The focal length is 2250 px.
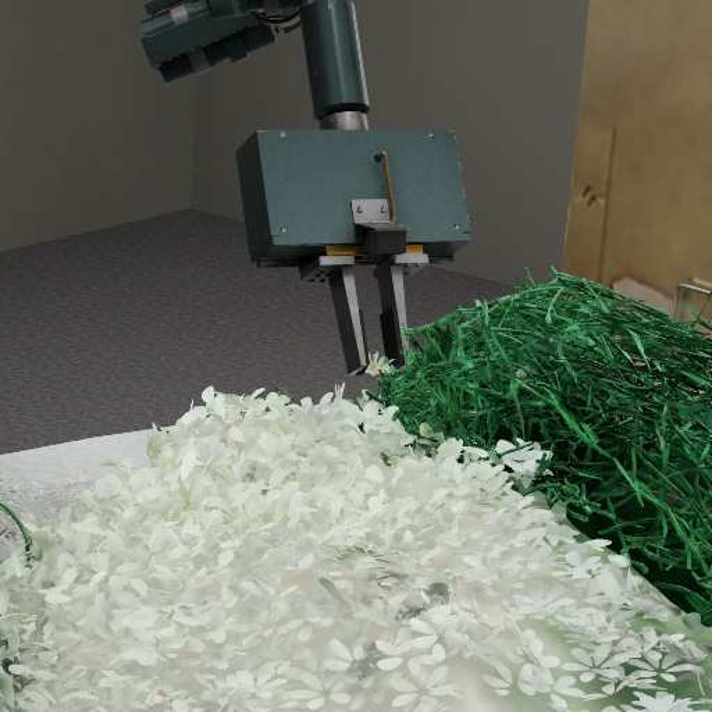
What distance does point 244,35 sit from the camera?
1.93 m

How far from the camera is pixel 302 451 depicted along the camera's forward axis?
51.13 inches

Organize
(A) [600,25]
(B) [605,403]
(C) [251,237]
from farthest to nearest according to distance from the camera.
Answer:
(A) [600,25] → (C) [251,237] → (B) [605,403]

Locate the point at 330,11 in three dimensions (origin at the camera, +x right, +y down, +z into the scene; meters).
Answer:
(-0.018, -0.242, 1.584)

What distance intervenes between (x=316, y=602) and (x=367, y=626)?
2.8 centimetres

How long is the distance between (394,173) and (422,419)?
30.4 centimetres

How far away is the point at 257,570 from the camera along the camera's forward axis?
1.09 m

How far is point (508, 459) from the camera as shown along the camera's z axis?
1.22m

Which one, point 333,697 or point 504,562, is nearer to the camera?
point 333,697

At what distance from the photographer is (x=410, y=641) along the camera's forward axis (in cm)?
103.6

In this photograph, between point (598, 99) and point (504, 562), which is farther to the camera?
point (598, 99)

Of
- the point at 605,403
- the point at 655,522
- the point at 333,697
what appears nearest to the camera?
the point at 333,697

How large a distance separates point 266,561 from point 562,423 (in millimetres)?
268

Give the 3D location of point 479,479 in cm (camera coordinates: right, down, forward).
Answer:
(6.5, 6.5, 118.2)

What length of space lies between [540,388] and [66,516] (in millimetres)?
273

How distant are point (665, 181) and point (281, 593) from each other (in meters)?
0.68

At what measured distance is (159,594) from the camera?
1.10 meters

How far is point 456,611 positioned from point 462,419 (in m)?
0.22

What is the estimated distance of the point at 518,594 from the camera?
111.1cm

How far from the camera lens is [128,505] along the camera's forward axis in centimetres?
124.3

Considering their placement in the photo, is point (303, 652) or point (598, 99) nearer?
point (303, 652)

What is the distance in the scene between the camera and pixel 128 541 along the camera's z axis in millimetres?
1208

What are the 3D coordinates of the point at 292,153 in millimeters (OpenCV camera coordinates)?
(-43, -138, 1540)
